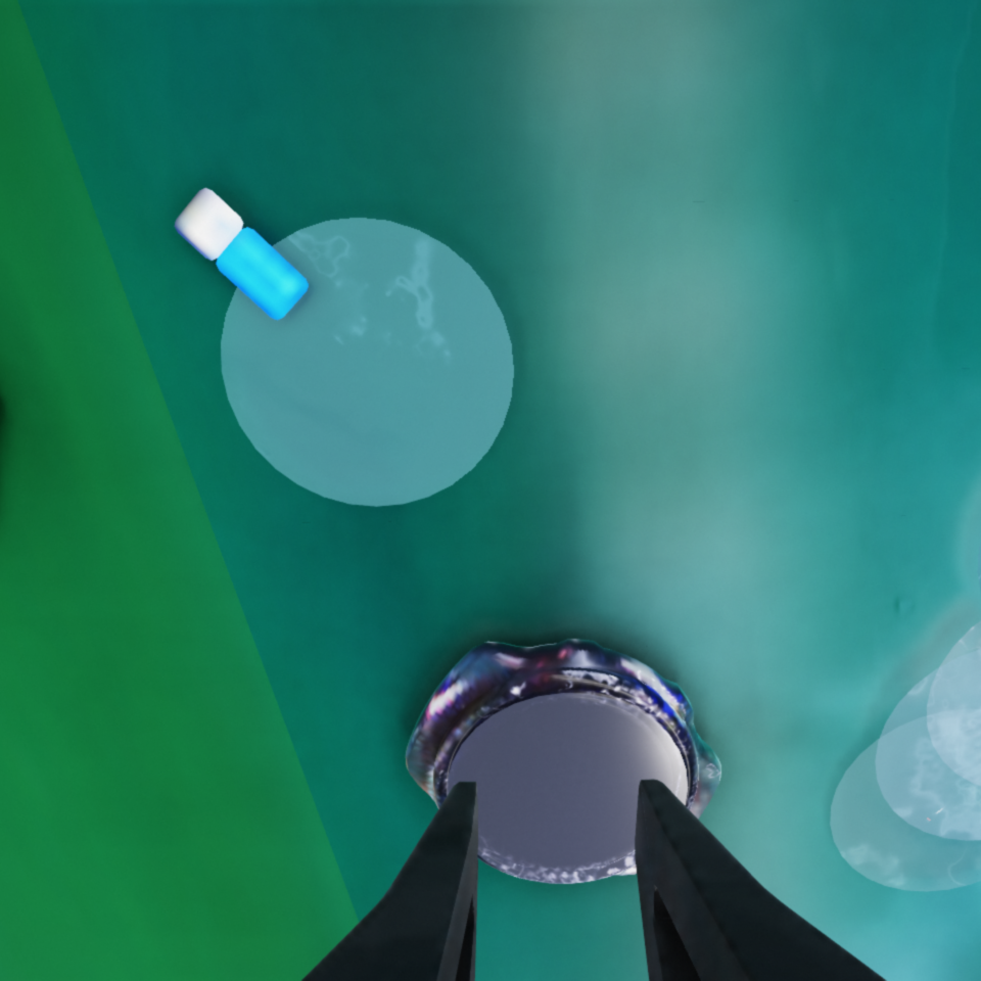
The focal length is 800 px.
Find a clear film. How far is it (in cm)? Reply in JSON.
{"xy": [363, 401], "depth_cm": 12.1}
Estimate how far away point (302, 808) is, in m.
0.155
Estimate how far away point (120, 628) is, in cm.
14.0
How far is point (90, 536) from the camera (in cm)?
13.3
